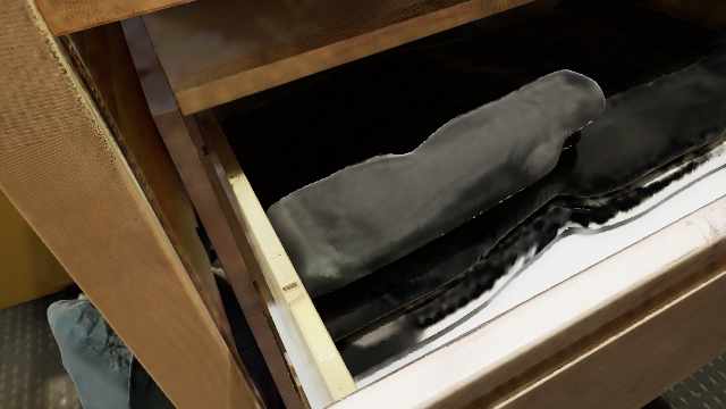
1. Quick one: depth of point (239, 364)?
~52.0 centimetres.
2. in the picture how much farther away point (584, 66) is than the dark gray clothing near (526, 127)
~16.8 centimetres.
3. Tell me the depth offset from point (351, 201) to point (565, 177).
~8.0 centimetres.
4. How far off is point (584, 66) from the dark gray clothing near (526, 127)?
~23.0 centimetres.
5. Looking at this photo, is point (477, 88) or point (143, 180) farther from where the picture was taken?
Point (477, 88).
